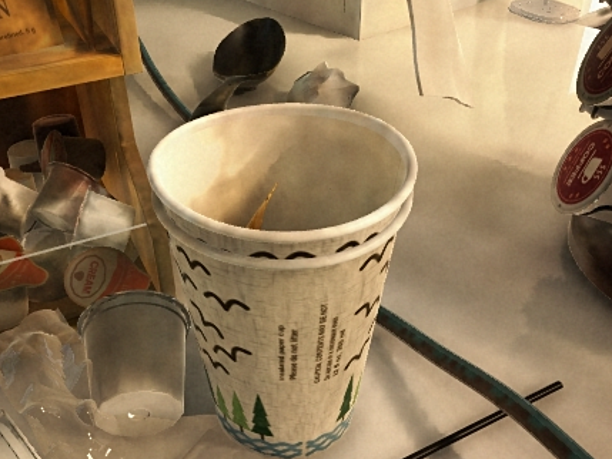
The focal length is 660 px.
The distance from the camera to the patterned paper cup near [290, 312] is 8.1 in.
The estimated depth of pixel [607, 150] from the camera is 12.8 in.
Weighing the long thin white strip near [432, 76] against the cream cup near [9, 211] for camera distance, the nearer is the long thin white strip.
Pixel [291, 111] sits 10.0 in from the camera.
